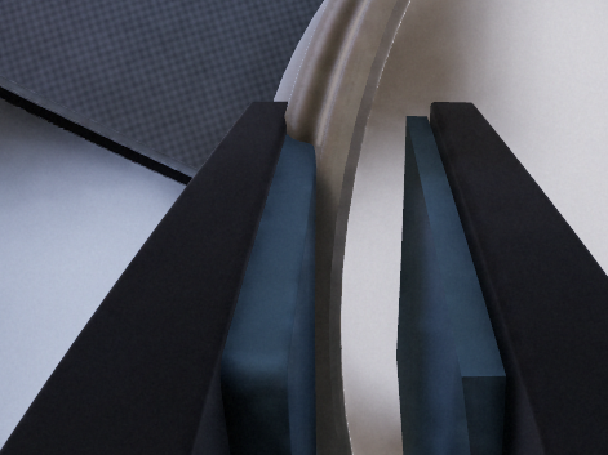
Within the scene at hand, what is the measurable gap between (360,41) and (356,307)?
0.211 feet

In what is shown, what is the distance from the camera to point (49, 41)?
0.104 m

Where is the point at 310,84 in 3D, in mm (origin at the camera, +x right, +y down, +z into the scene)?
(0, -12, 56)

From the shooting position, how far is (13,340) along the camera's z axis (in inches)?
4.39

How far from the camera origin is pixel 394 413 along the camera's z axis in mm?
110

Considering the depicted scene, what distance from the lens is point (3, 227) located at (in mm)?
109

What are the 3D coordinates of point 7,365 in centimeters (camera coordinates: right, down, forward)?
(-5.3, 2.5, 11.1)

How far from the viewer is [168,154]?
11.2 cm

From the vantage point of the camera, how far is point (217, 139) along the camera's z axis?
0.114m

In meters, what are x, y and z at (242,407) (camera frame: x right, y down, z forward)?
(-0.003, 0.008, 0.030)

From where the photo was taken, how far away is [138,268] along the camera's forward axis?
0.036 meters

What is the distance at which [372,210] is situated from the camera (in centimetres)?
10.8

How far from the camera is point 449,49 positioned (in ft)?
0.357
